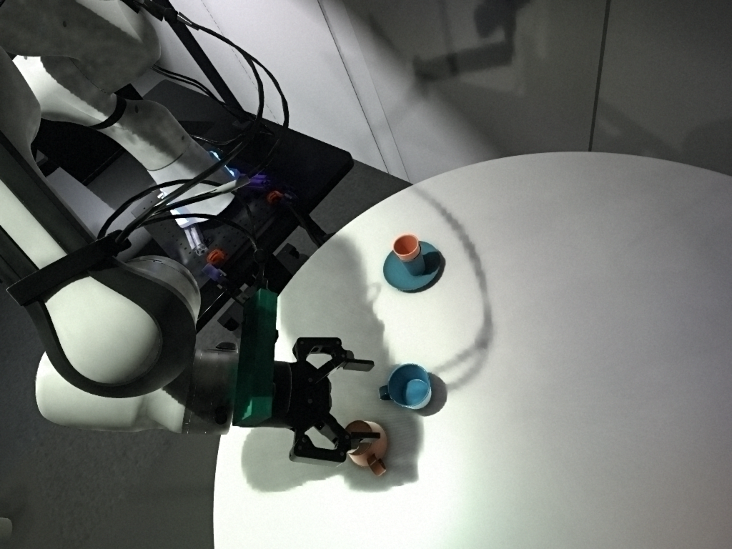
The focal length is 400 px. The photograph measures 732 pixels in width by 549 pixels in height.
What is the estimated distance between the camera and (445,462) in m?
0.50

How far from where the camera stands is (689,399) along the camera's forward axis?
0.45 m

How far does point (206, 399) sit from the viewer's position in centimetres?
39.6

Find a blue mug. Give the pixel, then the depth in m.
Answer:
(405, 381), 0.570 m

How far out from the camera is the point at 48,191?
0.28m

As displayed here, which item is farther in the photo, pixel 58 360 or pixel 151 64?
pixel 151 64

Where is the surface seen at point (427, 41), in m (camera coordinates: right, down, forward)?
(0.209, -0.788, 1.350)

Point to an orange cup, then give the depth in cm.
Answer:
(403, 249), 64.4 cm

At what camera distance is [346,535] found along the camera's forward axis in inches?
19.57

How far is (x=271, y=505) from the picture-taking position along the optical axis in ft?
1.80

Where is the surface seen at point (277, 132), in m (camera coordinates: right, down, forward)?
(-0.242, -0.388, 1.091)

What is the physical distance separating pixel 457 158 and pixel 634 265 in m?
1.28

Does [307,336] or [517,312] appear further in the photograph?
[307,336]

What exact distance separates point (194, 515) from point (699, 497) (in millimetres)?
1872

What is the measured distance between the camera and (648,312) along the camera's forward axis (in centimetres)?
51.3

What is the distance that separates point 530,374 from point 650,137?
2.637 ft

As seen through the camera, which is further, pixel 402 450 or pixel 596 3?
pixel 596 3

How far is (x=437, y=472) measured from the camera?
499 mm

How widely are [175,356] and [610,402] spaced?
47.8cm
